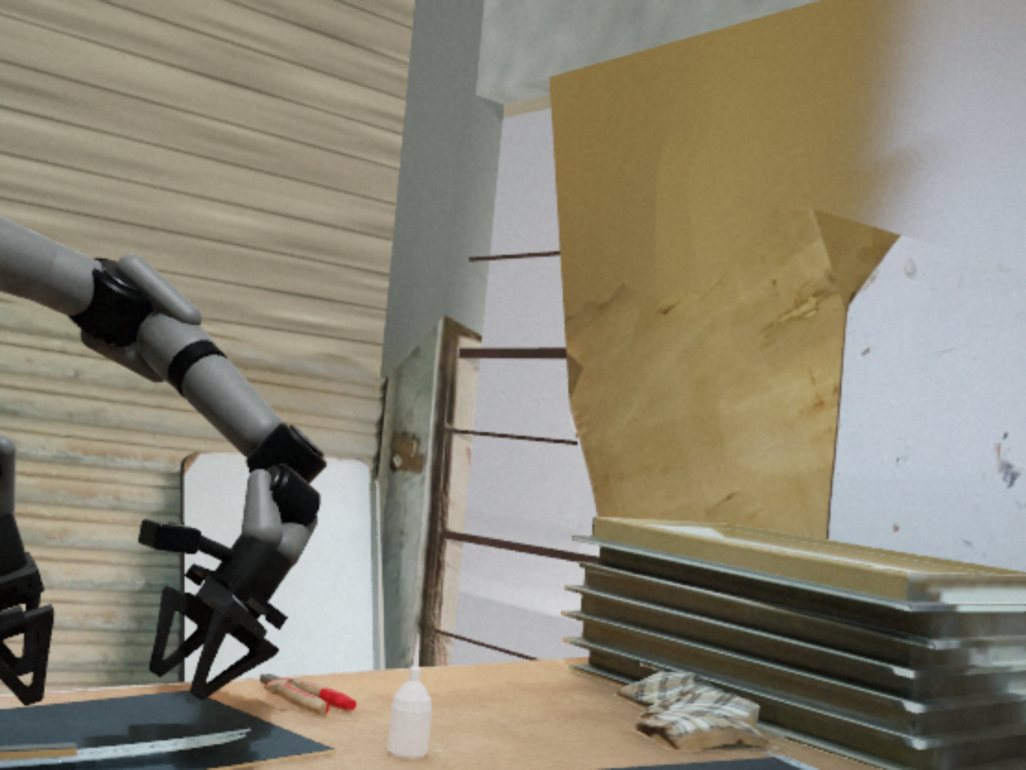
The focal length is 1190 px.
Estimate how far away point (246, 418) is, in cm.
119.9
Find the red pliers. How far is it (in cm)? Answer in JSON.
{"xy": [305, 689], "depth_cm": 136.0}
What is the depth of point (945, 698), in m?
1.297
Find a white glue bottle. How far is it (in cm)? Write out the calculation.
Location: (406, 724)
Edges: (407, 756), (413, 683)
Size in pixels = √((413 - 407)² + (756 - 683)²) = 73 px
True size ≈ 7.0 cm
Depth = focal length × true size / size in pixels = 1190 × 7.0 / 73 = 114.1 cm
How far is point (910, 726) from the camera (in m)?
1.266
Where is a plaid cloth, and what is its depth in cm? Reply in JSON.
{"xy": [726, 717], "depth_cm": 133.4}
